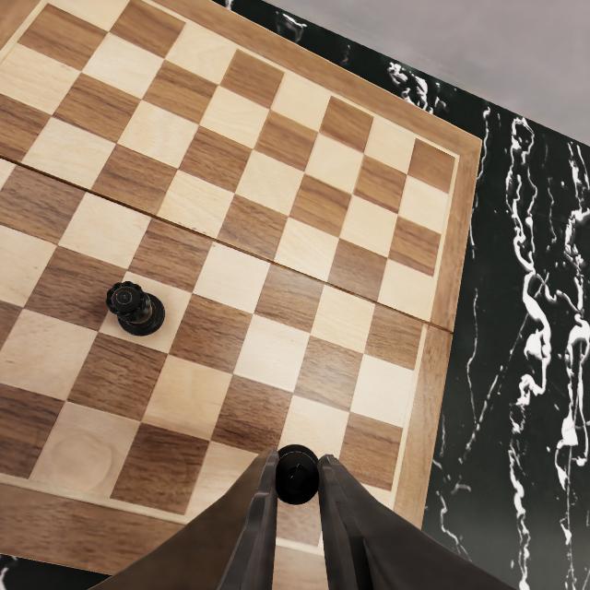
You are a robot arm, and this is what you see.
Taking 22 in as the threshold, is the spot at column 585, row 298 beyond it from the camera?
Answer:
Nope.
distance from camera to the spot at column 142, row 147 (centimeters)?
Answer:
About 17 cm from the camera.
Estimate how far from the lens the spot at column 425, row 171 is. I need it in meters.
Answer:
I'd estimate 0.22 m.
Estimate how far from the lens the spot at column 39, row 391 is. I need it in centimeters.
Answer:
It's about 14 cm away.
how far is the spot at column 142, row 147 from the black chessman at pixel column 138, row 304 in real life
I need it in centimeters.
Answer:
Approximately 9 cm.
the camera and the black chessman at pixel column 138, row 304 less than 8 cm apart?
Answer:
Nope.
